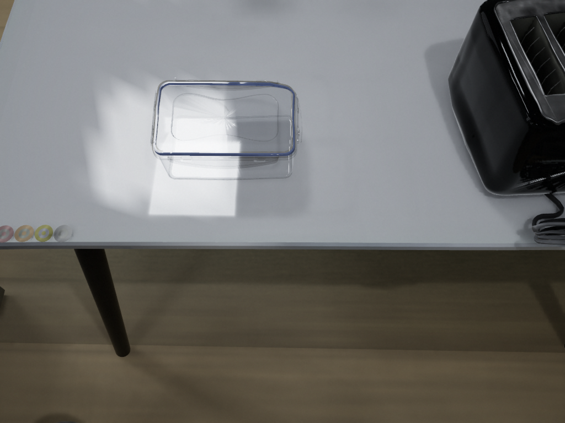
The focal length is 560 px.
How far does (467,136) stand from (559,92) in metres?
0.140

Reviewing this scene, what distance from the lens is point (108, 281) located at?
108.6cm

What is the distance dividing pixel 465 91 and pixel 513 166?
14.9 cm

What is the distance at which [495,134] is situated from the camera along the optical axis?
2.419 ft

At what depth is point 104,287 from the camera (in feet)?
3.568

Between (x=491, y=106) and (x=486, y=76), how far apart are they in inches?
1.61

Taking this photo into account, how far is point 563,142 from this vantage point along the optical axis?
2.228 feet

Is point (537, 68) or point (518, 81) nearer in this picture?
point (518, 81)

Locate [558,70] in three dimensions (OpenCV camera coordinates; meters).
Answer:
(0.342, -0.174, 0.699)

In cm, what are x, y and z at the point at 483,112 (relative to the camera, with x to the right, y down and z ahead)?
(27.0, -13.4, 75.9)

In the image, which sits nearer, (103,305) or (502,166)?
(502,166)

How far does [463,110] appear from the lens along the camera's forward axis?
0.823 metres

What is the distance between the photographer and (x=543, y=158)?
704 mm

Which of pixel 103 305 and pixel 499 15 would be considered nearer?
pixel 499 15

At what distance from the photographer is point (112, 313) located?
1199mm

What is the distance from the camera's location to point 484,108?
0.753 meters

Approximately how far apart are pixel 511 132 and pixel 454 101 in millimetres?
164
